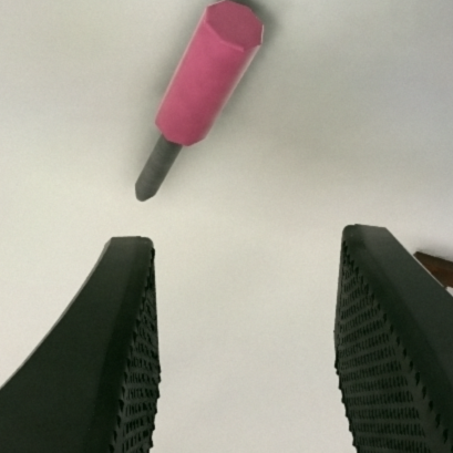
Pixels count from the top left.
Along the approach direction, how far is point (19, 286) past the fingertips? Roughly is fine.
11 cm or so.

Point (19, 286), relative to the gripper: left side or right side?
Left, no doubt.

